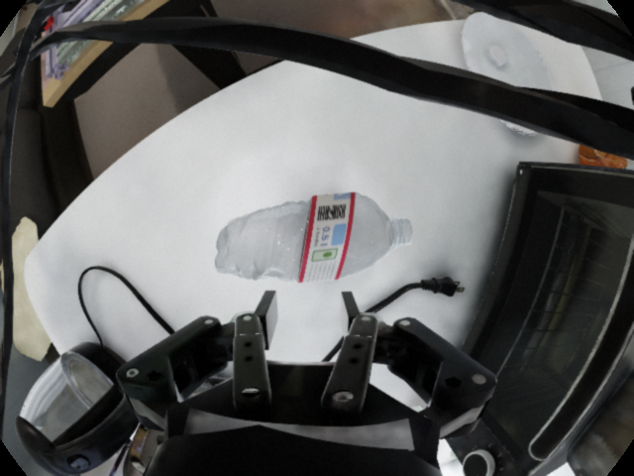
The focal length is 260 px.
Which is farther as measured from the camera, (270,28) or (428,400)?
(428,400)

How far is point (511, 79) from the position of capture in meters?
0.221

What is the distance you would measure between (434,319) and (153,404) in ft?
1.006

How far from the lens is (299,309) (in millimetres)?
279

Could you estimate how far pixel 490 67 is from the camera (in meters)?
0.217

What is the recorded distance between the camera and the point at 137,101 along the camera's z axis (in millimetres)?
869

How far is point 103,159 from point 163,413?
137.4 cm

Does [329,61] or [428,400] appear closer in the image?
[329,61]

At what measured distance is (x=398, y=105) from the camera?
0.237m

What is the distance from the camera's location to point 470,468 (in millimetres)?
167

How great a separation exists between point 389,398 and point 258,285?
221 mm

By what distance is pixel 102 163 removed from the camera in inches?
36.05

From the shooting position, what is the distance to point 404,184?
25.5cm

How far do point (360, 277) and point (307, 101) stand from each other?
0.191 m

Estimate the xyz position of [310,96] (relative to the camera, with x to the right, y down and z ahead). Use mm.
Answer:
(-6, -142, 234)

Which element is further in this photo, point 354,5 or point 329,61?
point 354,5

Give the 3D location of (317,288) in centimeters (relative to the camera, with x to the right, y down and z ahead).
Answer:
(0.1, 5.4, 27.4)
